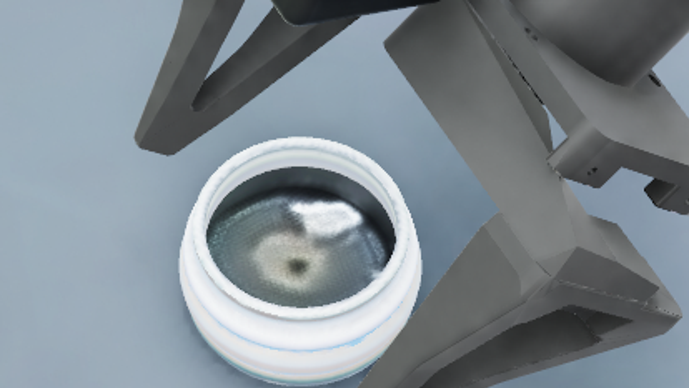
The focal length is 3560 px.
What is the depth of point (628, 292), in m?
0.783
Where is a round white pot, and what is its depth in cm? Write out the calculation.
Position in the image: (265, 283)
Edge pixels: (300, 138), (300, 385)
Size in the image = 385 - 138 = 247 px
Actual size: about 6.6 cm
Depth = focal length * actual size / size in the image = 3560 * 6.6 / 247 = 95.1 cm
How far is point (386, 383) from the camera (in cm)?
79.2
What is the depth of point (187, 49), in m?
0.824
